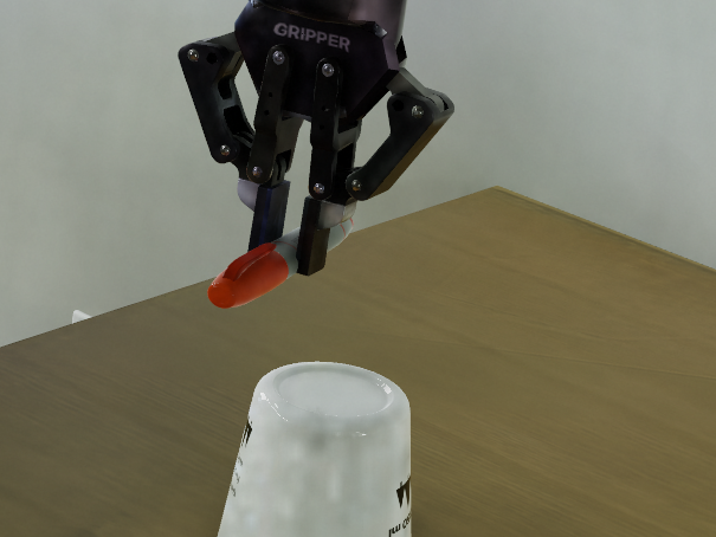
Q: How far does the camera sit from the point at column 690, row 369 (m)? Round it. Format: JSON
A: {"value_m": 1.6}
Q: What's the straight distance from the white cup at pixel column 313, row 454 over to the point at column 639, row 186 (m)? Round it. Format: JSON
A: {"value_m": 0.6}
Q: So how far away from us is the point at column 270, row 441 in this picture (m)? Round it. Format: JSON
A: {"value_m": 1.3}
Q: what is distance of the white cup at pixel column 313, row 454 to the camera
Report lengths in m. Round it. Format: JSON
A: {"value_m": 1.3}
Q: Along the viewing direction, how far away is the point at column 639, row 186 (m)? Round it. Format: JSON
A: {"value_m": 1.8}
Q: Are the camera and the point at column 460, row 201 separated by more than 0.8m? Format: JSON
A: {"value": true}
